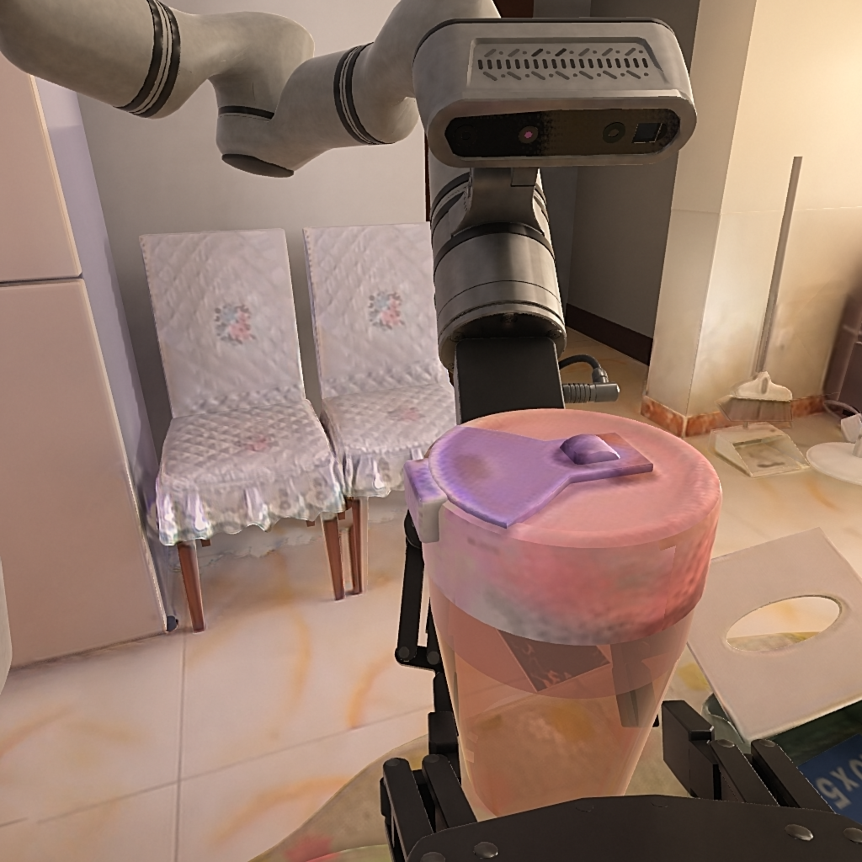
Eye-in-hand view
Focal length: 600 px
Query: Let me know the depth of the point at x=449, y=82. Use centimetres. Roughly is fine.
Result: ~20 centimetres
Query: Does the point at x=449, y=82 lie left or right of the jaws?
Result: Left
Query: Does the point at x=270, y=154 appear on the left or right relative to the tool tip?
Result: Left
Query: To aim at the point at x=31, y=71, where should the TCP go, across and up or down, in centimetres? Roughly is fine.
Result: 26 centimetres left / 30 centimetres up
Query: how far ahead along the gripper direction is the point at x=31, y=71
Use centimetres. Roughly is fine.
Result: ~17 centimetres
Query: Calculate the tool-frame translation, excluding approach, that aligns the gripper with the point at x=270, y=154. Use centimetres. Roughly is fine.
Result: 15 centimetres left / 31 centimetres up
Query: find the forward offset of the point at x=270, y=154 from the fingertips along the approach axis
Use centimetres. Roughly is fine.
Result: ~27 centimetres
